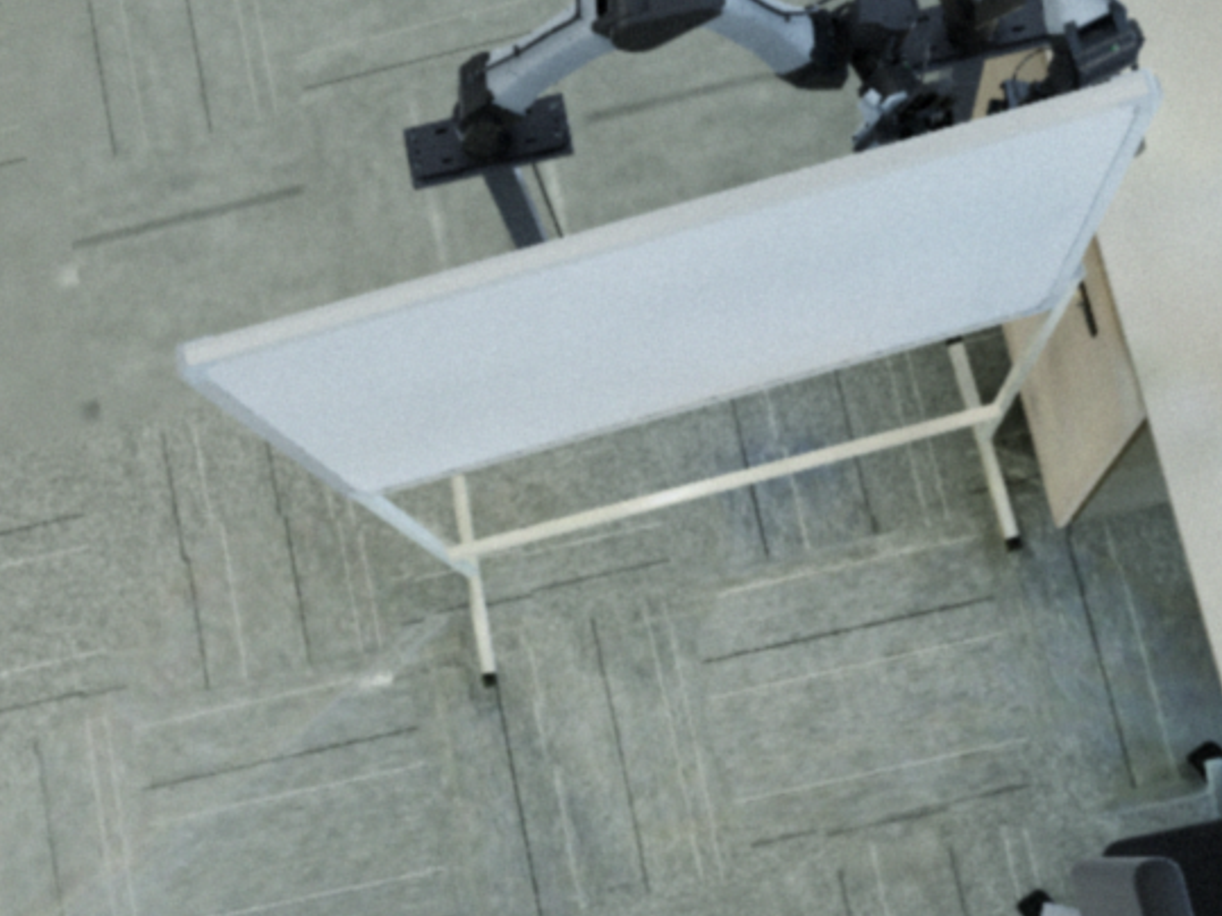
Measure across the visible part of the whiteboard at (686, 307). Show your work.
True size ≈ 90.5 cm
Endpoints: (254, 431), (1119, 184)
Apparent size = √((1119 − 254)² + (431 − 184)²) = 900 px
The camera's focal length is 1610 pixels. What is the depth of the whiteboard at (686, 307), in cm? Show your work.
Distance from the camera = focal length × true size ÷ apparent size = 1610 × 90.5 ÷ 900 = 161.9 cm
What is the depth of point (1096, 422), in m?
2.249
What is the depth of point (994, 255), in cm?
171.4
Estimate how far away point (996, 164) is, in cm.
145.8
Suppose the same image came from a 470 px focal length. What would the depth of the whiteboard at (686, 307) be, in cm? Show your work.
Distance from the camera = focal length × true size ÷ apparent size = 470 × 90.5 ÷ 900 = 47.3 cm
